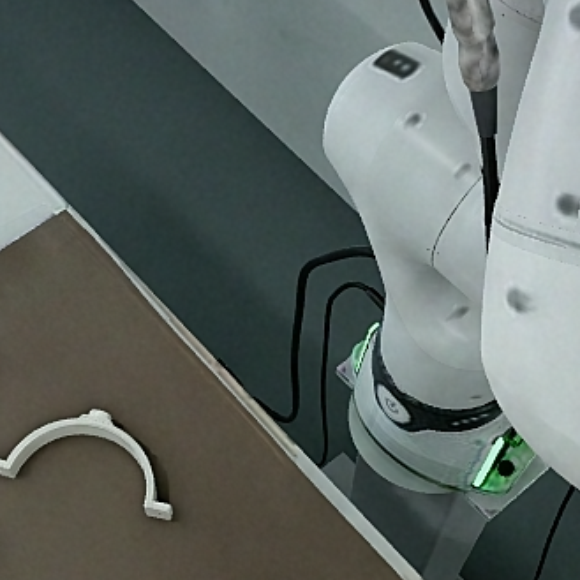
please estimate depth for point (55, 196)
Roughly is fine. Answer: Point (55, 196) sits about 103 centimetres away.
please estimate depth for point (394, 124)
Roughly is fine. Answer: Point (394, 124) sits about 70 centimetres away.
please estimate depth for point (513, 411)
Roughly is fine. Answer: Point (513, 411) sits about 36 centimetres away.
